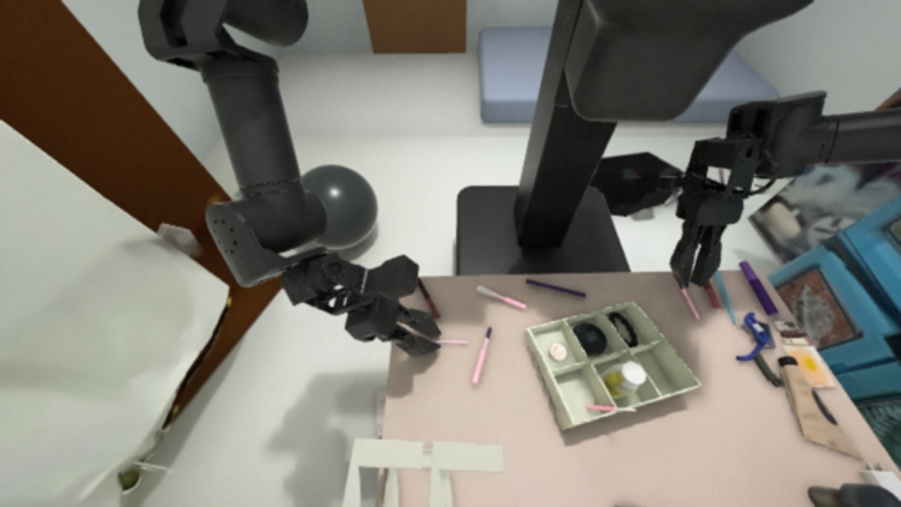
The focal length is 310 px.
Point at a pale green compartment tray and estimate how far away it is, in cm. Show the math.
Position in the image: (579, 386)
Edge pixels: (542, 380), (667, 341)
Size in pixels = √((667 - 542)² + (380 - 341)²) = 131 px
Actual size ≈ 23.1 cm
Distance from the camera = focal length · actual size / size in pixels = 310 · 23.1 / 131 = 54.7 cm
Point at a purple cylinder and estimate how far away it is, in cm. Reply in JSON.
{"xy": [763, 295], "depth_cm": 62.0}
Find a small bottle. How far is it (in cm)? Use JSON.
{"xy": [634, 376], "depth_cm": 46.7}
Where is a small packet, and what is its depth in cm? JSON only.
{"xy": [811, 375], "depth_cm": 54.4}
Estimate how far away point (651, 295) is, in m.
0.645
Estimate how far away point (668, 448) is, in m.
0.492
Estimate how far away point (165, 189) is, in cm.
83.5
